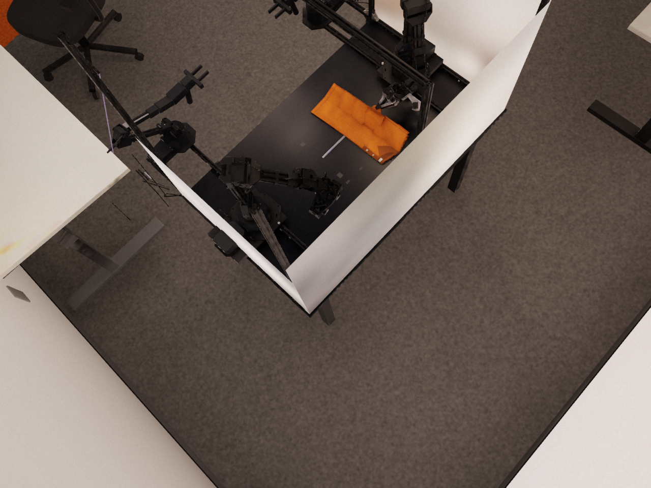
Operator: What distance is the surface at (326, 327) from the camera at? Roughly is fine.
Robot: 285 centimetres
Operator: Please report the distance between the lens and the shirt seen at (374, 133). Roughly is fine.
Robot: 233 centimetres
Operator: Tell me how far it is between the surface at (279, 427) and the shirt seen at (374, 133). Roughly is fine.
Robot: 150 centimetres
Operator: how far away is the surface at (202, 283) from the camera in this shot
Roughly is fine.
Robot: 297 centimetres
